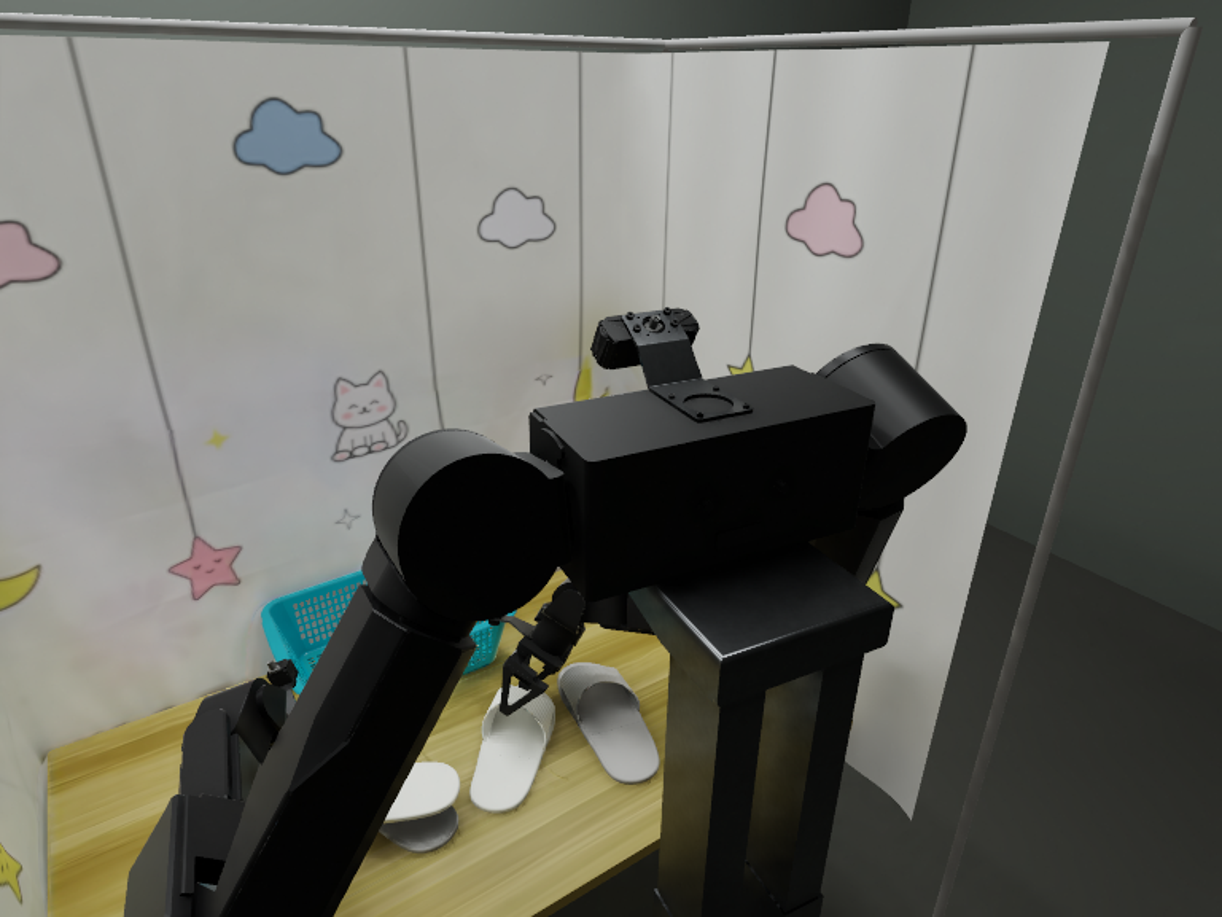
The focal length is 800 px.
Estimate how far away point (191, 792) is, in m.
0.699
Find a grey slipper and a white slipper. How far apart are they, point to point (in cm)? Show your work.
Grey slipper: at (600, 696), depth: about 122.7 cm
White slipper: at (513, 752), depth: about 112.5 cm
Difference in the image plane: about 13.1 cm
Depth difference = 122.7 - 112.5 = 10.2 cm
Distance = sqrt(difference in the image plane^2 + depth difference^2) = sqrt(13.1^2 + 10.2^2) = 16.6 cm
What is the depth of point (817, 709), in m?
0.626
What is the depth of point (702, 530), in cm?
61.5
